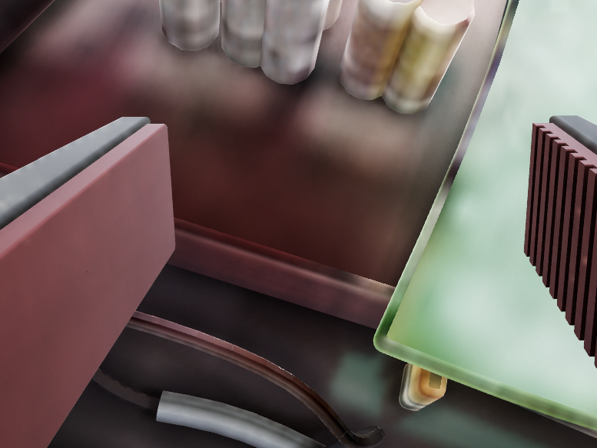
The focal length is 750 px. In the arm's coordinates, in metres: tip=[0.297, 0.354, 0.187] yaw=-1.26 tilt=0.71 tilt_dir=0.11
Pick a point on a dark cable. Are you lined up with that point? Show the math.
Dark cable: at (245, 421)
Where the gripper would land, going straight down: (290, 330)
Offset right in the image ≈ -0.011 m
Offset up in the image ≈ -0.026 m
Image right, in the arm's axes = (cos(yaw), sin(yaw)) = (cos(-1.26), sin(-1.26)) = (0.306, -0.952)
Image up, in the arm's axes = (-sin(yaw), cos(yaw)) = (0.952, 0.306)
Move = offset right * image right + offset up * image up = -0.011 * (0.306, -0.952) + (-0.026) * (0.952, 0.306) = (-0.028, 0.003) m
Target = tip + move = (0.297, 0.354) + (-0.028, 0.003) = (0.269, 0.357) m
Length of the move = sqrt((-0.028)^2 + 0.003^2) = 0.028 m
Lined up (within 0.02 m)? 0.028 >= 0.02, so no
